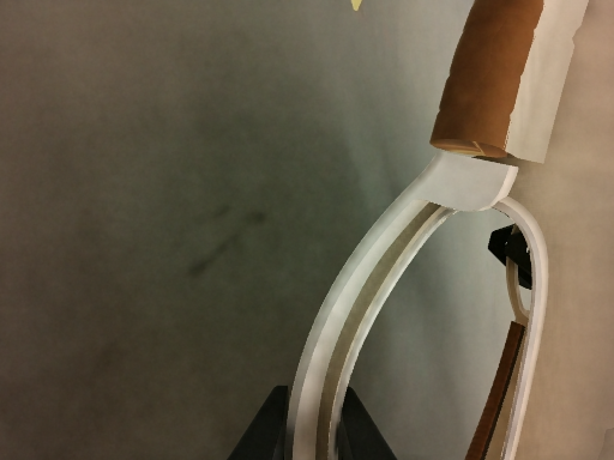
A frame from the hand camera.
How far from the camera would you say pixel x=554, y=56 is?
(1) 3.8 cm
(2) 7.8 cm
2
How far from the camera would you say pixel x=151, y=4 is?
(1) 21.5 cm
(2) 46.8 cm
1
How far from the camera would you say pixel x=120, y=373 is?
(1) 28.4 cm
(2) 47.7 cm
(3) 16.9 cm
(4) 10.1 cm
3
